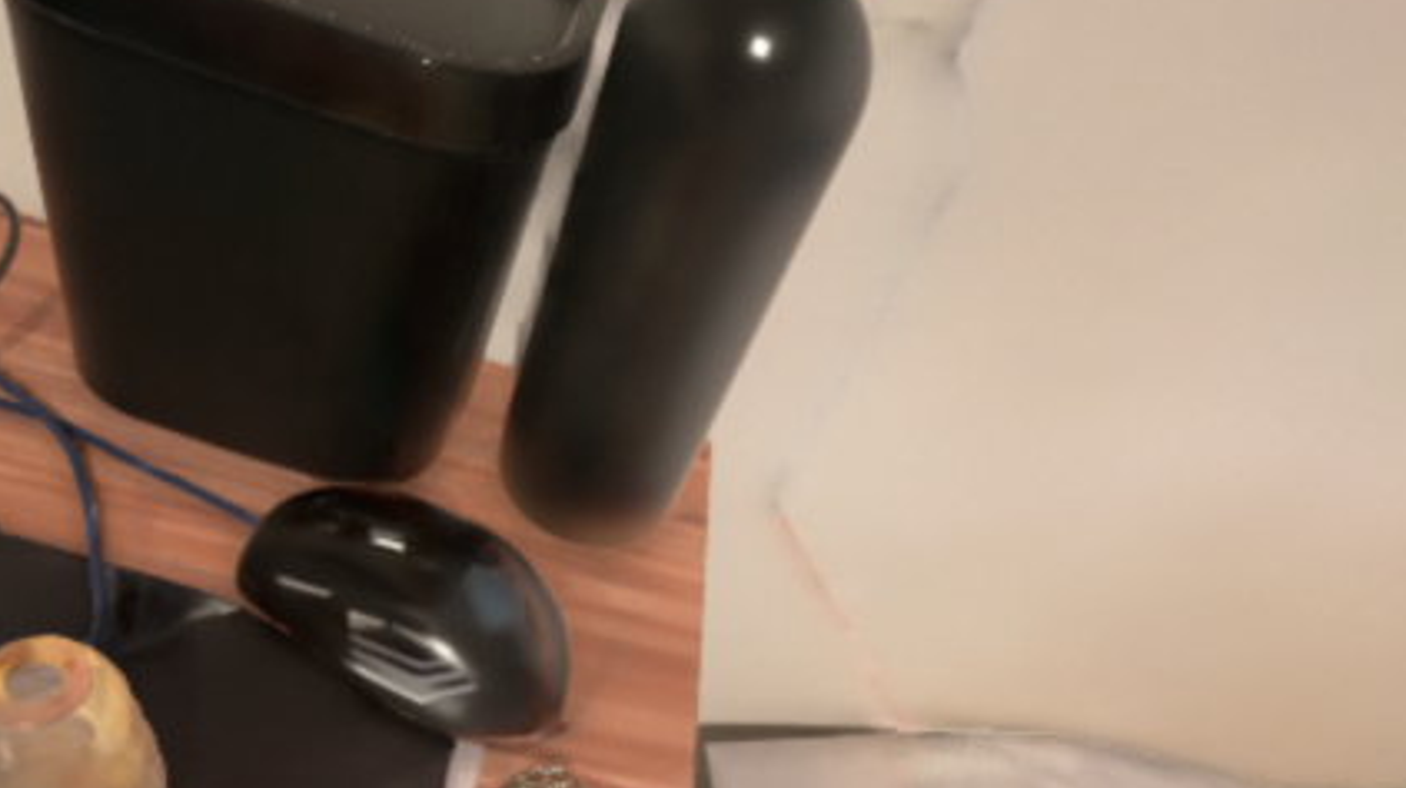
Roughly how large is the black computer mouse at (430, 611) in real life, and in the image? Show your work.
Actual span: about 12.4 cm
Endpoints: (276, 509), (564, 701)
Span in pixels = sqrt((564 - 276)^2 + (701 - 509)^2) = 346 px
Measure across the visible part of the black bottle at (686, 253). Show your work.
Actual span: about 7.8 cm
Endpoints: (562, 218), (780, 281)
Span in pixels = sqrt((780 - 562)^2 + (281 - 218)^2) = 227 px
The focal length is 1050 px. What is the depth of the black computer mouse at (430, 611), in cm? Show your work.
Distance from the camera = focal length * actual span / span in pixels = 1050 * 12.4 / 346 = 37.6 cm
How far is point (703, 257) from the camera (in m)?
0.338
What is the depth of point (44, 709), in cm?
24.6
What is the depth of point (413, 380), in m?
0.384
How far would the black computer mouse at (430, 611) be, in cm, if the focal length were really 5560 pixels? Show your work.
Distance from the camera = focal length * actual span / span in pixels = 5560 * 12.4 / 346 = 199.3 cm
